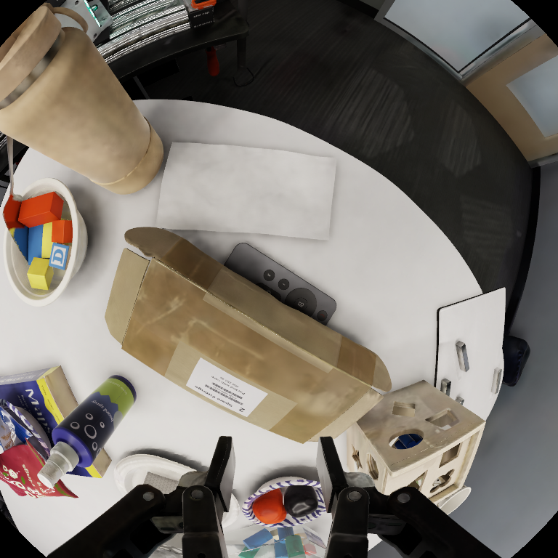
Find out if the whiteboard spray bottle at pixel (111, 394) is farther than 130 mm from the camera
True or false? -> True
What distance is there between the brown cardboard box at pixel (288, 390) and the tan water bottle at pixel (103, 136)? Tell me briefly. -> Roughly 284 mm.
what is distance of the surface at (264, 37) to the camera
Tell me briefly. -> Roughly 970 mm from the viewpoint.
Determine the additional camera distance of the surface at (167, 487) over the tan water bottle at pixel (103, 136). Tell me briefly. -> 125 mm.
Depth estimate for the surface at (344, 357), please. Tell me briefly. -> 235 mm.
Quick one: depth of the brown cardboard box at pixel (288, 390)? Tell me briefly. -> Around 230 mm.
